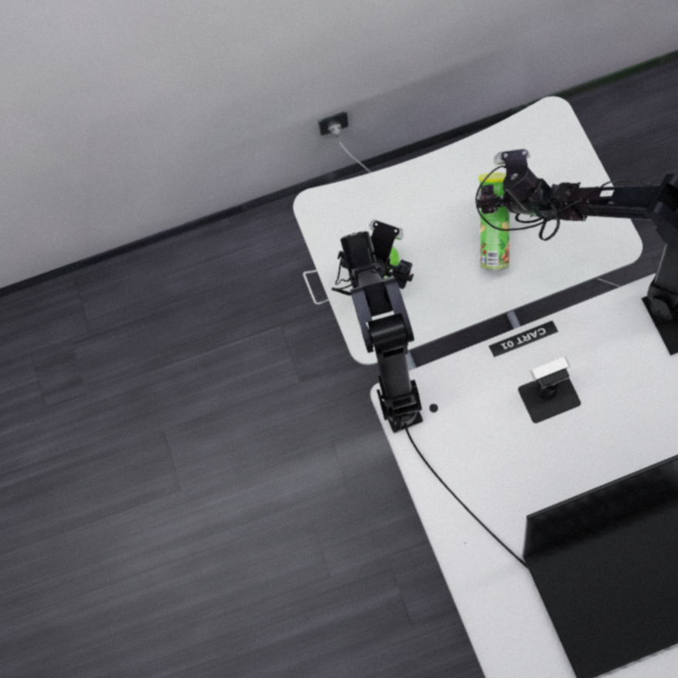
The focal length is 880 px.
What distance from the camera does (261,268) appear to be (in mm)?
2780

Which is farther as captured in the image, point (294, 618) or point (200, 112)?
point (294, 618)

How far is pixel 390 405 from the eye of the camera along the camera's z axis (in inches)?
69.14

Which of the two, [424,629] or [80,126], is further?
[424,629]

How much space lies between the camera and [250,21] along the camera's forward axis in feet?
6.46

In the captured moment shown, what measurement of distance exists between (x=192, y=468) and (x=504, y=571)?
115.5cm

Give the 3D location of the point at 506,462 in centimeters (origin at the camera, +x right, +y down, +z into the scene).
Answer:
(34.8, 25.6, 183.0)

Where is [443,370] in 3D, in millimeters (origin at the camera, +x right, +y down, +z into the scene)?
(225, 68, 1890)

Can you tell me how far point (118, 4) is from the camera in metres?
1.78

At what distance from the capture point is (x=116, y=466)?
2643 mm

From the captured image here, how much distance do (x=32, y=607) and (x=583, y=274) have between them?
5.929 feet

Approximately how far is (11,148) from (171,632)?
55.03 inches

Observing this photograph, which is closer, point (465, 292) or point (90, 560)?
point (465, 292)

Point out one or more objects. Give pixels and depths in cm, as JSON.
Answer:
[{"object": "laptop", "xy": [592, 565], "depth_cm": 174.6}]

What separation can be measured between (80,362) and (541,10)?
5.574 ft

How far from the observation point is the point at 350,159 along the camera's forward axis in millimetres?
2754

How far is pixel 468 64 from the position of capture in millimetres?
2468

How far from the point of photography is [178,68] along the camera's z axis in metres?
2.04
